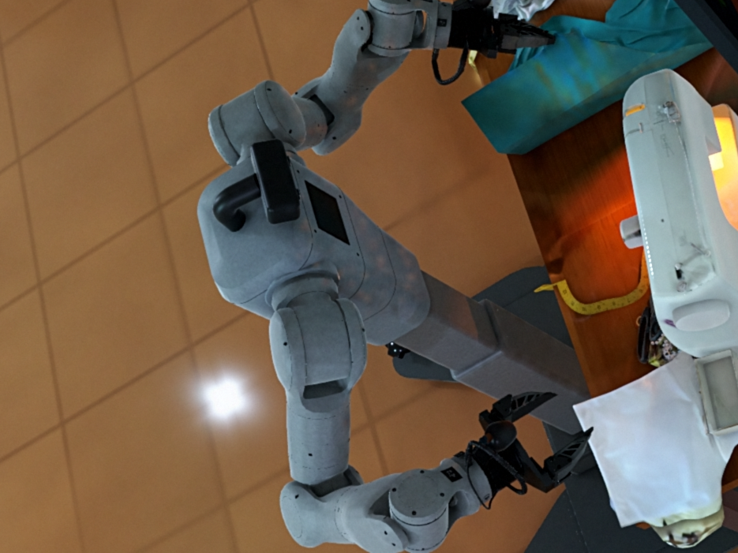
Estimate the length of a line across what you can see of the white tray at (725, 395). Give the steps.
Actual size ≈ 12.0 cm
Edge pixels: (714, 353), (732, 432)
Size in the image = sqrt((732 - 714)^2 + (432 - 353)^2) = 81 px
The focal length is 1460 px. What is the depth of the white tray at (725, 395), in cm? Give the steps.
Depth = focal length * actual size / size in the image = 1460 * 12.0 / 81 = 216.3 cm
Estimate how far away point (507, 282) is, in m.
3.35
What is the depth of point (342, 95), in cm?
245.1
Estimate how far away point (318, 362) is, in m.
2.02
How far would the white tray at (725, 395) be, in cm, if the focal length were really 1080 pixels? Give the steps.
Depth = focal length * actual size / size in the image = 1080 * 12.0 / 81 = 160.0 cm
